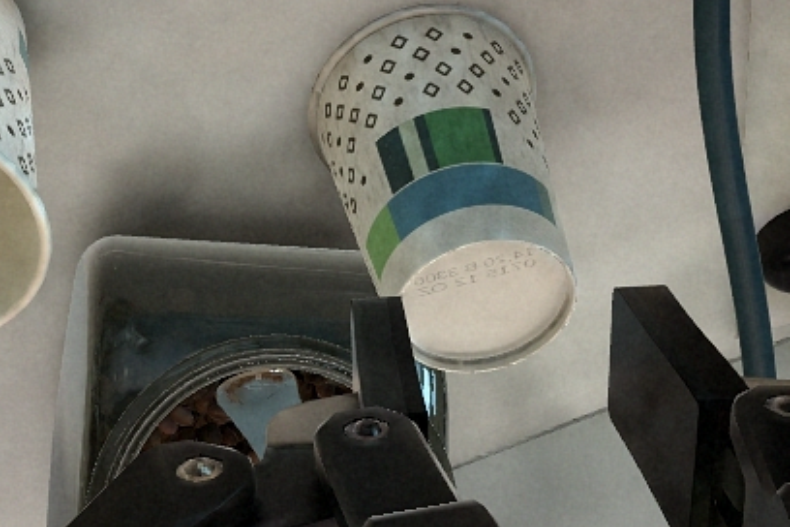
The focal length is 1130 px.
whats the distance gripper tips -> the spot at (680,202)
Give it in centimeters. 34.9 cm
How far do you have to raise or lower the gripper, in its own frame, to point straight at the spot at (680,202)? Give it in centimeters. down: 7.5 cm
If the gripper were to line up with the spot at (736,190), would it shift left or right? right
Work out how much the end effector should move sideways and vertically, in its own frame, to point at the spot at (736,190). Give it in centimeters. right: 8.2 cm; down: 1.2 cm
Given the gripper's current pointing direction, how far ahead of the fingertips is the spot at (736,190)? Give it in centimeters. 12.4 cm
